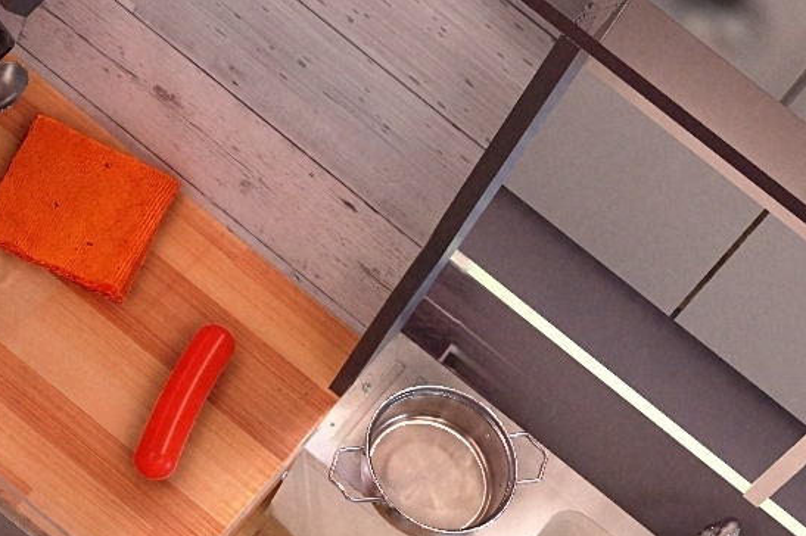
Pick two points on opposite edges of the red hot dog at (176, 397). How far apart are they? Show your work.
Real span ≈ 2.6 cm
Opposite edges: (162, 390), (200, 409)
Apparent span = √((200 − 162)² + (409 − 390)²) = 42 px
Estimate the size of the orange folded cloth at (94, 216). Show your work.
Real span ≈ 10.2 cm
Opposite edges: (4, 172), (151, 244)
Apparent span = √((151 − 4)² + (244 − 172)²) = 164 px
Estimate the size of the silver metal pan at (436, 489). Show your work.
Real span ≈ 9.7 cm
Opposite edges: (377, 409), (494, 519)
Apparent span = √((494 − 377)² + (519 − 409)²) = 161 px
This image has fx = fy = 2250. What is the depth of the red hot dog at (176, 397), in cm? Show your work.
Depth = focal length × real span / apparent span = 2250 × 2.6 / 42 = 139.3 cm
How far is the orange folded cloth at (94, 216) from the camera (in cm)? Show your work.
Depth = focal length × real span / apparent span = 2250 × 10.2 / 164 = 139.9 cm
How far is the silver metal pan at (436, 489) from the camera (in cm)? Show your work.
Depth = focal length × real span / apparent span = 2250 × 9.7 / 161 = 135.6 cm
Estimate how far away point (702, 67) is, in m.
1.13
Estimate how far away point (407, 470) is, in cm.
137.9
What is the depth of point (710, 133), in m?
1.08
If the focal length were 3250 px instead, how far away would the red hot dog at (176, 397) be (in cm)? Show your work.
Depth = focal length × real span / apparent span = 3250 × 2.6 / 42 = 201.2 cm
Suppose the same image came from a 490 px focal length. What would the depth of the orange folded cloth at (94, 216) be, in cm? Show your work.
Depth = focal length × real span / apparent span = 490 × 10.2 / 164 = 30.5 cm
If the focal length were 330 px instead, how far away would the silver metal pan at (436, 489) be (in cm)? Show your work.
Depth = focal length × real span / apparent span = 330 × 9.7 / 161 = 19.9 cm
